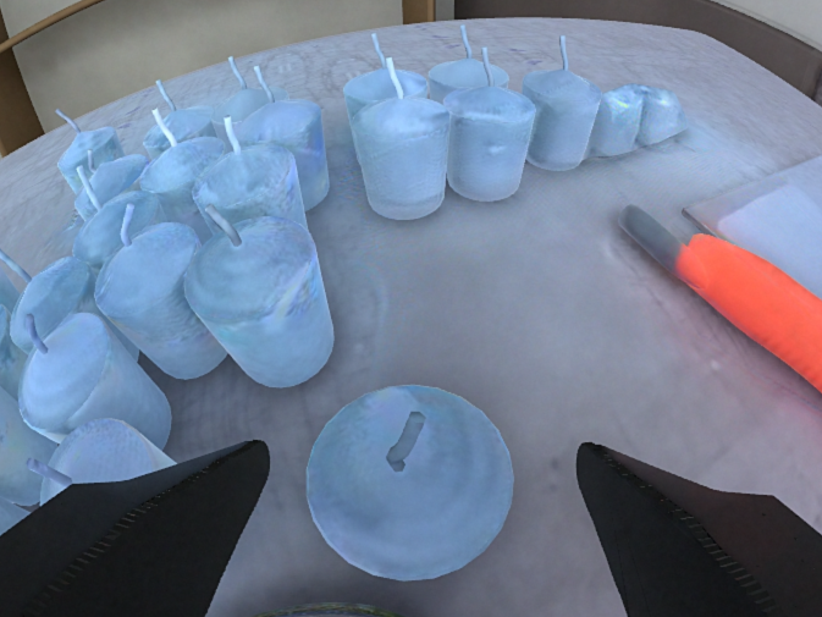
- how much left or right till im lined up with the spot at pixel (274, 286)
A) left by 37 millimetres B) right by 37 millimetres
- A
- Move the end effector until it points at the spot at pixel (435, 397) — how far in each direction, sideways and vertical?
- Right by 2 millimetres, then up by 7 millimetres
- Before grasping the spot at pixel (104, 411), should you move the gripper right?
A) No B) Yes
- A
- What's the along-axis gap between the gripper tips and the spot at pixel (435, 397)?
- 13 millimetres
- Is the gripper going to be short of the spot at pixel (104, 411) even after moving 29 millimetres in the direction it points?
A) No B) Yes
- A
- How far is the spot at pixel (274, 286) beyond where the jaws currently end, along the gripper axis?
A) 31 millimetres B) 59 millimetres
- A
- What is the up/down distance the TCP must travel in the tool frame to align with the spot at pixel (274, 286)?
A) down by 27 millimetres B) up by 27 millimetres
- B
